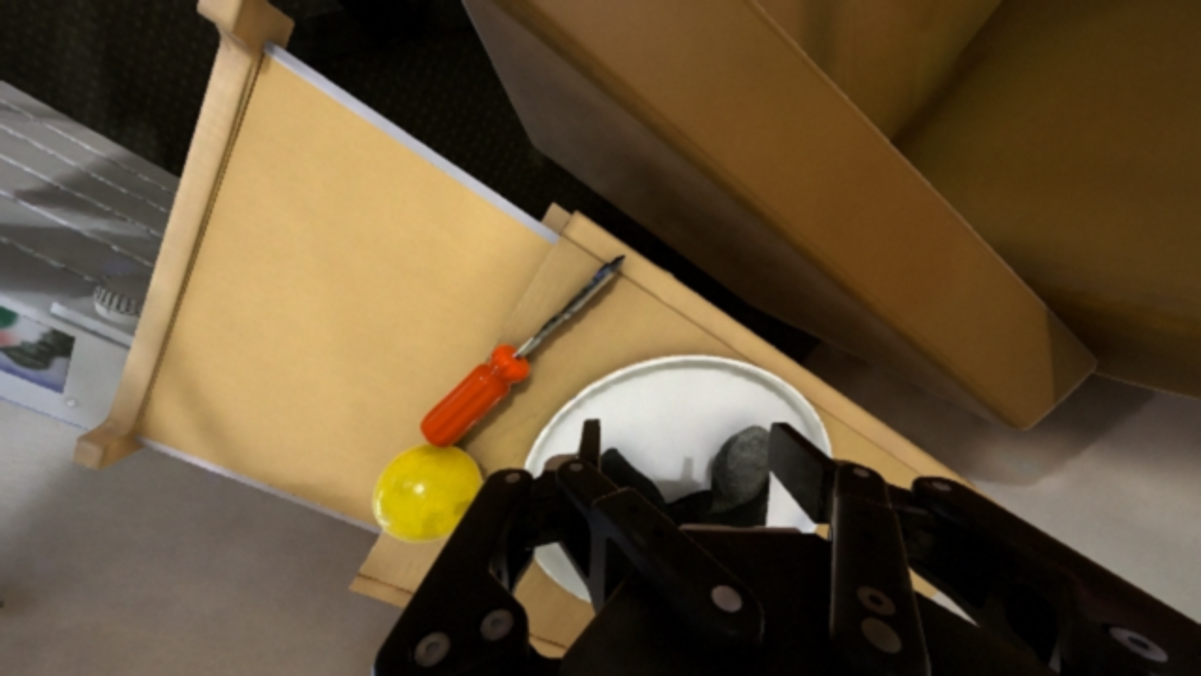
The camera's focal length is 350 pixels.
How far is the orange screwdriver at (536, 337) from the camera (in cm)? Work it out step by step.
True size ~ 18.8 cm
Edge pixels: (427, 441), (624, 255)
Apparent size = sqrt((624 - 427)**2 + (441 - 255)**2) = 271 px
Distance from the camera = focal length * true size / apparent size = 350 * 18.8 / 271 = 24.3 cm
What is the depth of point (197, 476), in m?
0.407
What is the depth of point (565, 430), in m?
0.277
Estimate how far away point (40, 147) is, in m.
0.535
